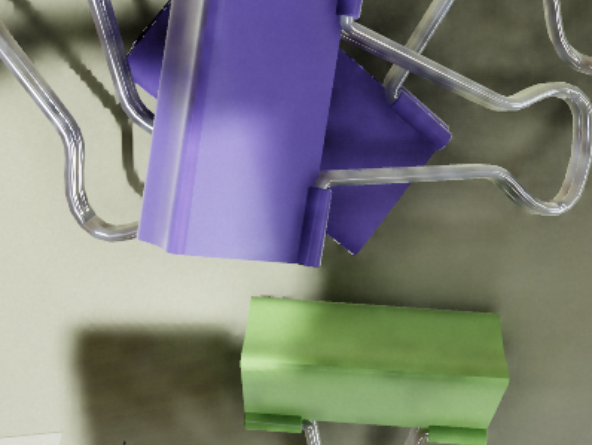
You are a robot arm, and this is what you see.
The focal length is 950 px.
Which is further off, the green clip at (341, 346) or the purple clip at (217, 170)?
Comparing how far the green clip at (341, 346) and the purple clip at (217, 170) are from the camera, the farther is the green clip.
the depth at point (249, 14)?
Seen from the camera, point (249, 14) lies at a depth of 8.5 centimeters.
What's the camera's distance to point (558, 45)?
In this image, the depth of point (558, 45) is roughly 9.6 centimeters.
